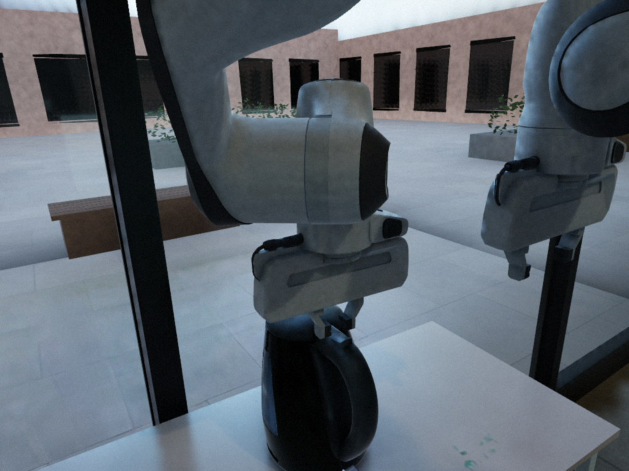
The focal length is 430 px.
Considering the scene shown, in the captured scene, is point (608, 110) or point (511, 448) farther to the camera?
point (511, 448)

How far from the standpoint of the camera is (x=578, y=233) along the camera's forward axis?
0.52 m

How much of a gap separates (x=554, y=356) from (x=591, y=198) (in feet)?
4.23

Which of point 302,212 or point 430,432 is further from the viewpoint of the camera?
point 430,432

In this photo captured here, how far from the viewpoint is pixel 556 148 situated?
0.43 metres

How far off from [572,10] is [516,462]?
582 mm

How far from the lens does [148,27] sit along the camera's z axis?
224mm

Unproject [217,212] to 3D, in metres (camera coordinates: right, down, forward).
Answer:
(-0.084, -0.020, 0.373)

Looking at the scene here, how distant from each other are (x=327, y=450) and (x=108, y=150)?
1.721 ft

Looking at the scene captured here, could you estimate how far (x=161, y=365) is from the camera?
0.72 m

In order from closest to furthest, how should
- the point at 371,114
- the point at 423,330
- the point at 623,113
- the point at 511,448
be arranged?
1. the point at 623,113
2. the point at 371,114
3. the point at 511,448
4. the point at 423,330

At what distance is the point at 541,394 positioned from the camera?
755 mm

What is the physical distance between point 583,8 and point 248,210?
35.8 cm

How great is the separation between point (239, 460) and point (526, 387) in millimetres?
515

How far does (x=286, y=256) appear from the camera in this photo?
1.524 feet

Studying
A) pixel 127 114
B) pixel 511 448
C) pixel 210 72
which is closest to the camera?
pixel 210 72

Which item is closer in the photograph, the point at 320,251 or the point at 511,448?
the point at 320,251

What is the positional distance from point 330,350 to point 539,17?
42.9cm

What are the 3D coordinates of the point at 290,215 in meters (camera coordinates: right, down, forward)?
(-0.021, -0.017, 0.371)

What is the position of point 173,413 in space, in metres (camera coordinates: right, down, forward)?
(-0.249, 0.314, 0.760)

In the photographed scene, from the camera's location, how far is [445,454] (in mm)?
636

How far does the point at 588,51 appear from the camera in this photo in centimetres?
31.4

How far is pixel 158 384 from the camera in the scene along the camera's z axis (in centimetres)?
73.0
